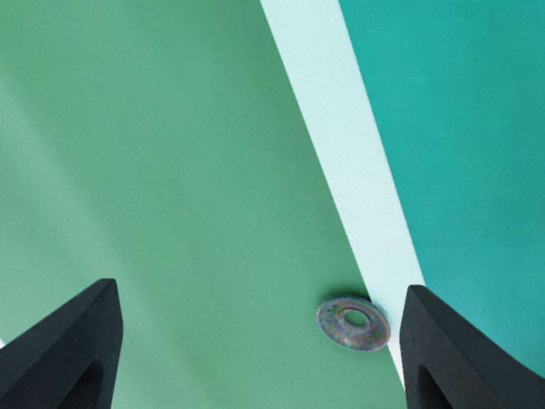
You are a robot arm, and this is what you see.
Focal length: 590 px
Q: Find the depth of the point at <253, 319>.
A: Its depth is about 355 millimetres.
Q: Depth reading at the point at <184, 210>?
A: The point at <184, 210> sits about 320 millimetres away.
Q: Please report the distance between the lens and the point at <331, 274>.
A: Maybe 309 millimetres.
